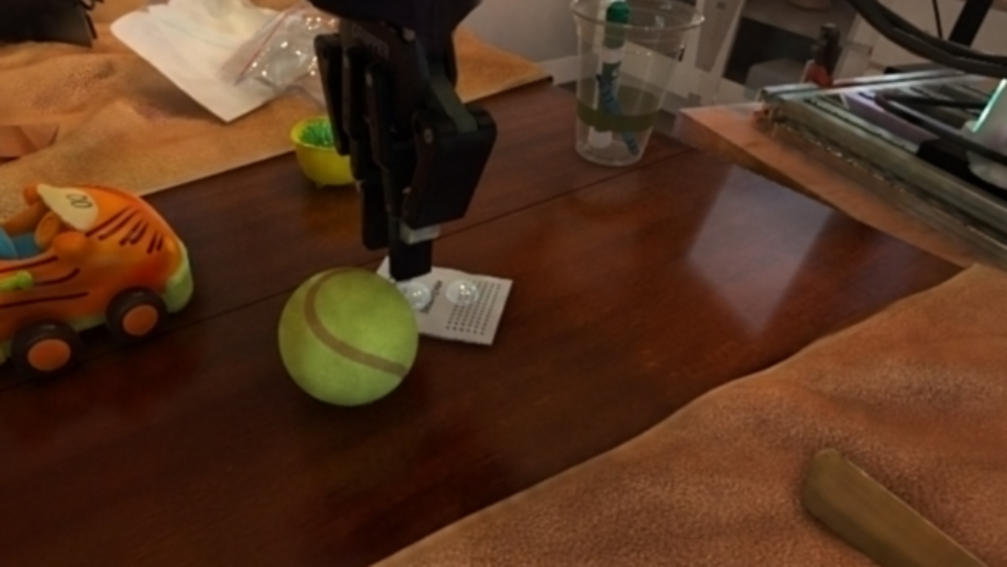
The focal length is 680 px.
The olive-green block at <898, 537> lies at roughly 26.2 centimeters from the camera.
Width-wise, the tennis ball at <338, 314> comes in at 6.1 centimeters.
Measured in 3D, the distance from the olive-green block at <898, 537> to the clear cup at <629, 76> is 35.4 centimeters.
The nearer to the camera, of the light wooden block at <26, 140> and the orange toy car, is the orange toy car.
